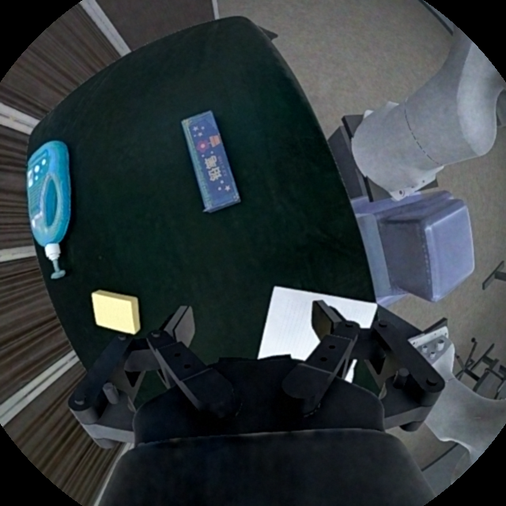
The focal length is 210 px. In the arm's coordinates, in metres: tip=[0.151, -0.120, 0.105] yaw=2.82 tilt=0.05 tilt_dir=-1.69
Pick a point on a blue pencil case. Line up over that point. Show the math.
Blue pencil case: at (194, 128)
Spot straight below the gripper: (250, 266)
Offset right in the image ≈ -0.083 m
Offset up in the image ≈ 0.233 m
Image right, in the arm's axes = (cos(yaw), sin(yaw)) = (cos(2.82), sin(2.82)) = (-0.949, 0.316)
Image up, in the arm's axes = (-sin(yaw), cos(yaw)) = (-0.316, -0.949)
Move = offset right × image right + offset up × image up = -0.083 × (-0.949, 0.316) + 0.233 × (-0.316, -0.949) = (0.005, -0.247) m
Goal = tip + move = (0.151, -0.120) + (0.005, -0.247) = (0.156, -0.367) m
Length of the move = √(0.005² + (-0.247)²) = 0.247 m
Lined up to begin with (within 0.02 m)? 0.247 ≥ 0.02, so no
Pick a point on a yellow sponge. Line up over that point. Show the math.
Yellow sponge: at (113, 314)
Spot straight below the gripper: (250, 266)
Offset right in the image ≈ -0.265 m
Offset up in the image ≈ -0.081 m
Image right, in the arm's axes = (cos(yaw), sin(yaw)) = (cos(2.82), sin(2.82)) = (-0.949, 0.316)
Image up, in the arm's axes = (-sin(yaw), cos(yaw)) = (-0.316, -0.949)
Move = offset right × image right + offset up × image up = -0.265 × (-0.949, 0.316) + (-0.081) × (-0.316, -0.949) = (0.277, -0.007) m
Goal = tip + move = (0.151, -0.120) + (0.277, -0.007) = (0.428, -0.127) m
Length of the move = √(0.277² + (-0.007)²) = 0.277 m
Lined up to begin with (within 0.02 m)? 0.277 ≥ 0.02, so no
